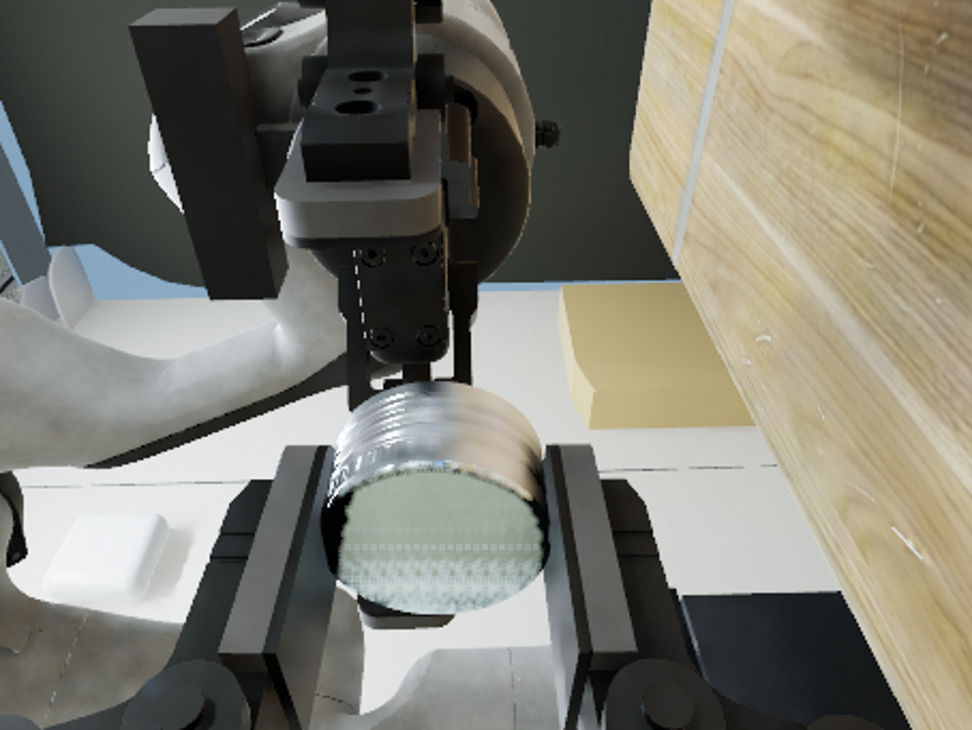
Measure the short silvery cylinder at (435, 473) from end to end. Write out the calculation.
Actual span ~ 3.9 cm
Edges: (435, 381), (435, 614)
Span in the image = 614 - 381 = 233 px
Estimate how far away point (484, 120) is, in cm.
18.9
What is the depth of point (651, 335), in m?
1.751
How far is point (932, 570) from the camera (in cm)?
28.3
